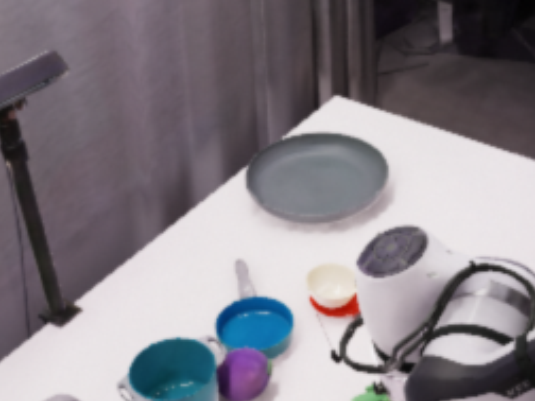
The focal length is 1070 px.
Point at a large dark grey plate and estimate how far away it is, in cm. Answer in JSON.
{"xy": [325, 164], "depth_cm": 192.8}
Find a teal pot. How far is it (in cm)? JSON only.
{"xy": [177, 395], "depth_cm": 146.5}
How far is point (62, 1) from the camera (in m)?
2.115
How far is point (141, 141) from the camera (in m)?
2.444
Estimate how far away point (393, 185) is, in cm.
188.4
